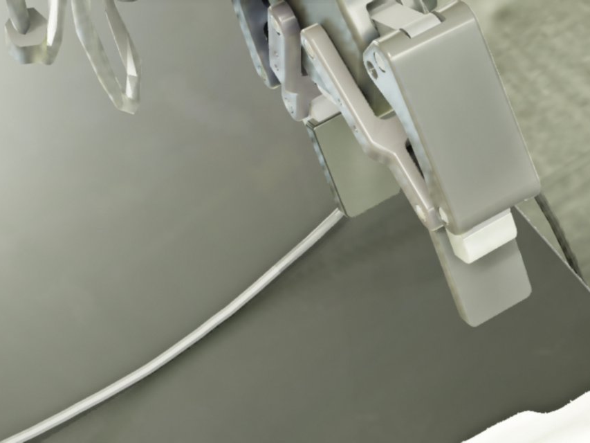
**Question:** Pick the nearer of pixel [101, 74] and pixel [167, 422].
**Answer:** pixel [101, 74]

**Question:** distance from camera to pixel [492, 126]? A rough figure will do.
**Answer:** 52 cm

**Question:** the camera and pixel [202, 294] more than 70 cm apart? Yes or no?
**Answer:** yes

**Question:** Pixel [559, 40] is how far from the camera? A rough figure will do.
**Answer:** 258 cm

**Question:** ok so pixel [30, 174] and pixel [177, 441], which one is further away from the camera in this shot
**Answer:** pixel [30, 174]

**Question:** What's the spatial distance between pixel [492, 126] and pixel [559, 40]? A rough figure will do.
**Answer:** 209 cm

